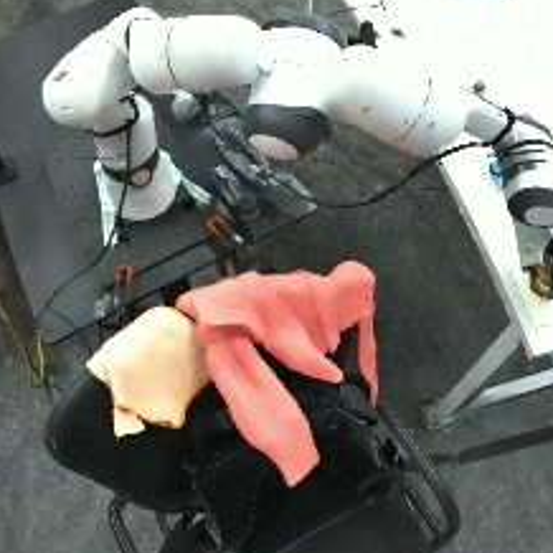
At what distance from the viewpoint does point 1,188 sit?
1.139 metres

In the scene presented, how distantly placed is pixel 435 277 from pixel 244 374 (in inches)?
51.07

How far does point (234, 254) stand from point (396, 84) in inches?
22.97

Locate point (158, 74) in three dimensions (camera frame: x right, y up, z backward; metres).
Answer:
(-0.159, 0.271, -0.661)

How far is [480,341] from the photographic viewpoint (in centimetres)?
174.8

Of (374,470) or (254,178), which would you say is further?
(254,178)

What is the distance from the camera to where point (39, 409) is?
1.609m

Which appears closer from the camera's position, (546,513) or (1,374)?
(546,513)

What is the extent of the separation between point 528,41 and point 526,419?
4.045ft

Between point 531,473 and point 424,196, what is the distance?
115.2 centimetres

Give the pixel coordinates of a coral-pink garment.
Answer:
[265, 303]

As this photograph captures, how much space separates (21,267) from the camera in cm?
102.5

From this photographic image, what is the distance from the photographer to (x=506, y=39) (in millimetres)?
1403

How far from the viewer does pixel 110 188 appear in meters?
0.972

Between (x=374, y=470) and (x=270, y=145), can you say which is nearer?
(x=270, y=145)

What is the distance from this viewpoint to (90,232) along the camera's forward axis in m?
1.051

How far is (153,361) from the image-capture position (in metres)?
0.720

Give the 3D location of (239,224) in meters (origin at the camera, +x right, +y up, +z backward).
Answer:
(-0.076, 0.107, -1.077)
